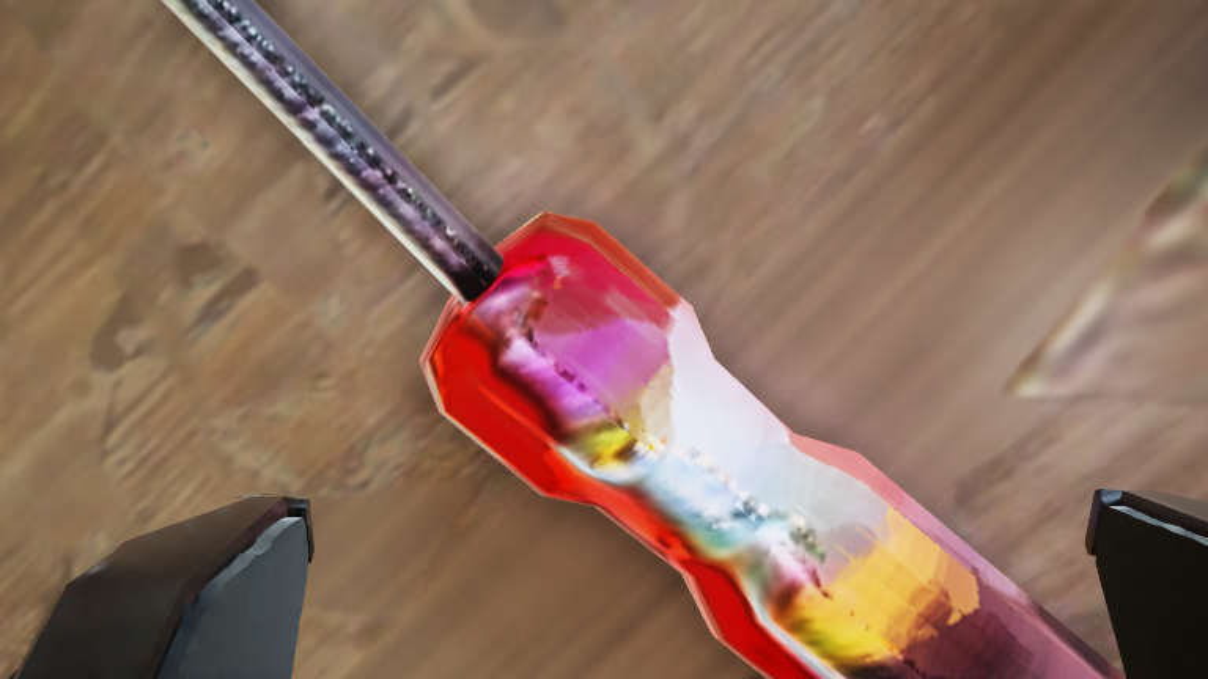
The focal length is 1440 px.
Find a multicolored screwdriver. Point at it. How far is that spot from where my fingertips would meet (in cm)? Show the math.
Where the fingertips would meet: at (715, 517), depth: about 11.6 cm
Multicolored screwdriver: at (729, 505), depth: about 14.5 cm
Ahead = object depth - fingertip depth = 14.5 - 11.6 = 2.9 cm
Right of the fingertips: about 0.4 cm
Down from the fingertips: about 0.2 cm
Distance = sqrt(ahead^2 + right^2 + down^2) = sqrt(2.9^2 + 0.4^2 + 0.2^2) = 2.9 cm
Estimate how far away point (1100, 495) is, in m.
0.113
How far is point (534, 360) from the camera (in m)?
0.137
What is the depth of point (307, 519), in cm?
11.2
